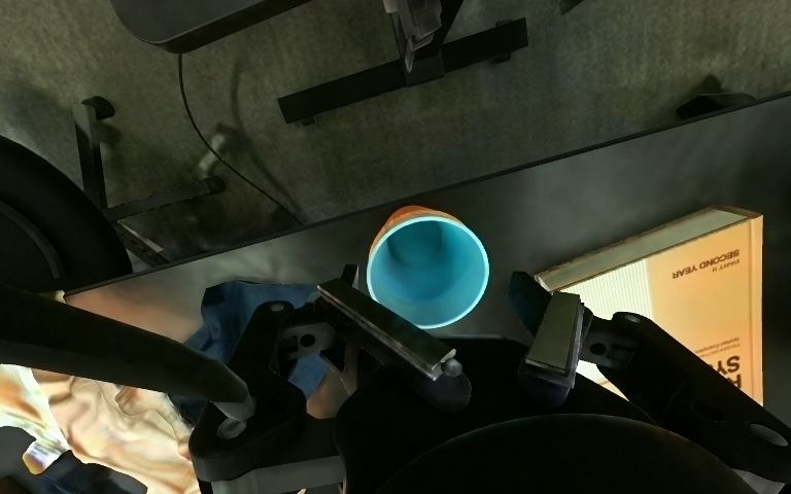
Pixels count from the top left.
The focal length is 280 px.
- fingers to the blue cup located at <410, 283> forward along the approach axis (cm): 5.1
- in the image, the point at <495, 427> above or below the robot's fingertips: below
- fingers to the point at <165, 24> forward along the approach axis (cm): 5.4
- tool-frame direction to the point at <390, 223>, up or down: up
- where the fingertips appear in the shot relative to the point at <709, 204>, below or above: below
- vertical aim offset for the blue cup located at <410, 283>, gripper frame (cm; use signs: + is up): -3.3
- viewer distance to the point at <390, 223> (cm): 18.4
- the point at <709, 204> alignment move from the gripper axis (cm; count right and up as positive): (29.4, 2.2)
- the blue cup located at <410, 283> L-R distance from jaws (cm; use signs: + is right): -0.8
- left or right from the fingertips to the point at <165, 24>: left
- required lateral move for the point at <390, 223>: left
